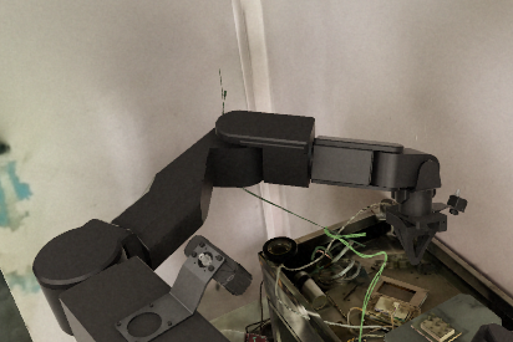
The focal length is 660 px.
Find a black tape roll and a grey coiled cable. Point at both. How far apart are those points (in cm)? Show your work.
Black tape roll: pixel (294, 249), depth ≈ 138.7 cm
Grey coiled cable: pixel (328, 275), depth ≈ 143.8 cm
Gap across the image ≈ 9.7 cm
Depth gap = 143.8 − 138.7 = 5.1 cm
Straight-line distance = √(gap across the image² + depth gap²) = √(9.7² + 5.1²) = 11.0 cm
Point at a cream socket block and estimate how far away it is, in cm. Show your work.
Pixel: (428, 323)
Edge pixels: (420, 318), (450, 340)
Span in pixels = √((450 − 420)² + (340 − 318)²) = 37 px
Actual span ≈ 6.8 cm
Distance = focal length × actual span ÷ span in pixels = 660 × 6.8 ÷ 37 = 121.3 cm
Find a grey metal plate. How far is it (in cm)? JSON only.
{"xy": [473, 311], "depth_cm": 120.2}
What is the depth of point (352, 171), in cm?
110.1
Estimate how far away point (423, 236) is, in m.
1.182
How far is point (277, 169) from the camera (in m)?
1.111
